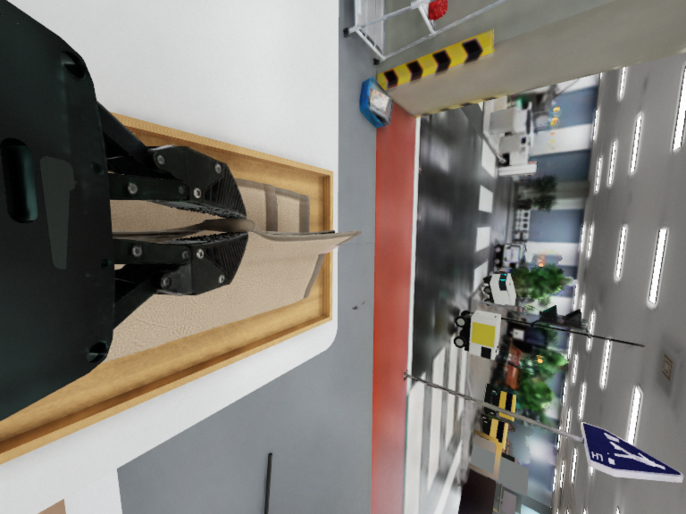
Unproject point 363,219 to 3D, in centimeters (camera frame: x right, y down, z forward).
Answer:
(16.4, -29.6, 206.0)

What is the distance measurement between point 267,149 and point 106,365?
30.0 cm

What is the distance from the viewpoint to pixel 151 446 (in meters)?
0.282

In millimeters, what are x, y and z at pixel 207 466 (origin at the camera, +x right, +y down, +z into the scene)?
(-599, 927, 1168)

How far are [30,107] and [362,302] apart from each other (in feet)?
6.970

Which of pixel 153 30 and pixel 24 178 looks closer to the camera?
pixel 24 178

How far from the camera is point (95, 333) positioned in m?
0.067

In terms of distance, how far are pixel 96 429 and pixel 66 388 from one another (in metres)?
0.055

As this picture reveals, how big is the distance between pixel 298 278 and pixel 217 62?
0.279 m

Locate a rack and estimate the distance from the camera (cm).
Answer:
[370,23], 160.7 cm

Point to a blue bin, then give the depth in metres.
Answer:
(363, 105), 1.873 metres

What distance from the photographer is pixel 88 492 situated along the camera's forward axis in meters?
0.848

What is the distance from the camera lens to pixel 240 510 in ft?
4.352

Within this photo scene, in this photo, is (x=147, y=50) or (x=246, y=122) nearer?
(x=147, y=50)

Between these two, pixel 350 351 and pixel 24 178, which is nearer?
pixel 24 178

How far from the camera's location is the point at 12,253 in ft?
0.168

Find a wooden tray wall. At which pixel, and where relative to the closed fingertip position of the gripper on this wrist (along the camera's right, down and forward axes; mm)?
(91, 414), offset (-135, 157, 24)

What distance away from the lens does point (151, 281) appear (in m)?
0.106

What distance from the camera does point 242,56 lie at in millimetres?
328

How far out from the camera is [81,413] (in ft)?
0.737
